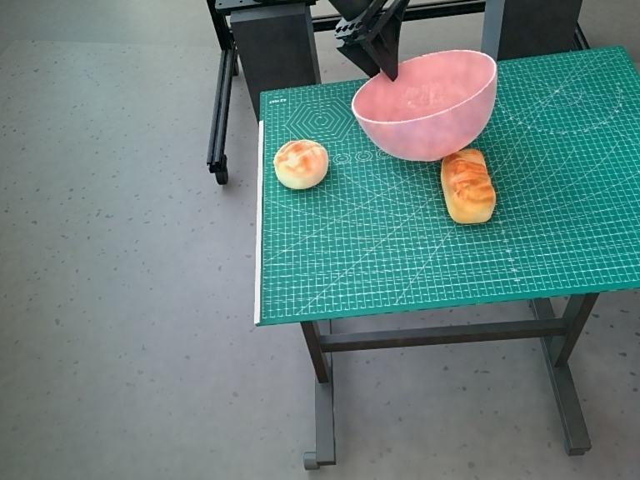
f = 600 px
Camera-to-pixel 436,290 range? Use m. Answer in a sentence.
Answer:
That's 0.75 m.
Has the pink bowl at 452,88 got more than 2 m of space between it and the camera? Answer yes or no.
Answer:
no
Tell me the distance between the camera and the light brown bread at 292,167. Use m. Tell me briefly.
Answer:
0.85 m.
What's the range from the camera to pixel 12,453? Use m. Answer in a sentence.
Answer:
Pixel 12,453 sits about 1.46 m away.
how far is it the pink bowl at 452,88 to the light brown bread at 292,167
Use m. Answer in a sentence.
Answer:
I get 0.27 m.
